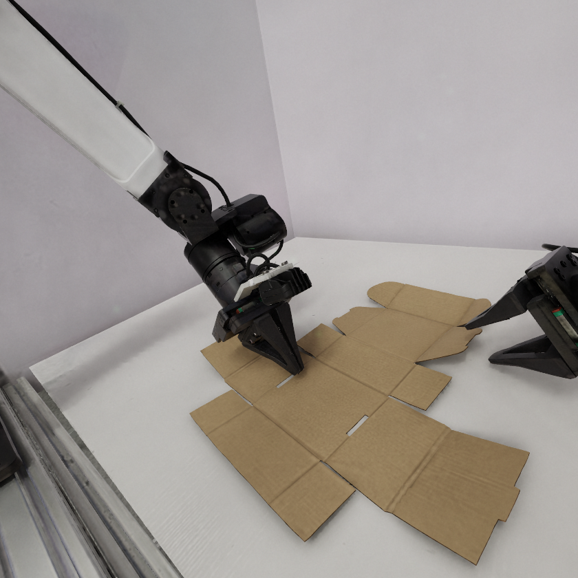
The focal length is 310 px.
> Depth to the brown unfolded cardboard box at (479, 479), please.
Approximately 209 mm.
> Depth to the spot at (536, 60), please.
Approximately 517 mm.
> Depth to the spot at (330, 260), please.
Approximately 720 mm.
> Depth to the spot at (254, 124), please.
Approximately 820 mm.
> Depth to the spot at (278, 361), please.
Approximately 363 mm.
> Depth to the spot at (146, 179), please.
Approximately 317 mm.
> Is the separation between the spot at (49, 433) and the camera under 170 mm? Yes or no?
No.
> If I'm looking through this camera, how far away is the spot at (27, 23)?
Approximately 263 mm.
